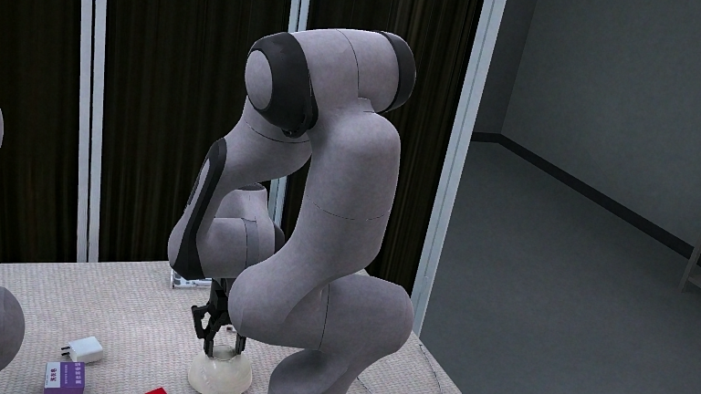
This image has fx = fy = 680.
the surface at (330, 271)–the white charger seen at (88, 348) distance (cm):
67.3
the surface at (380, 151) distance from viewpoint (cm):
76.4
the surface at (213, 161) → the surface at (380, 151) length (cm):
29.8
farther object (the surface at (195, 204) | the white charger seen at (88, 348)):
white charger seen at (88, 348)
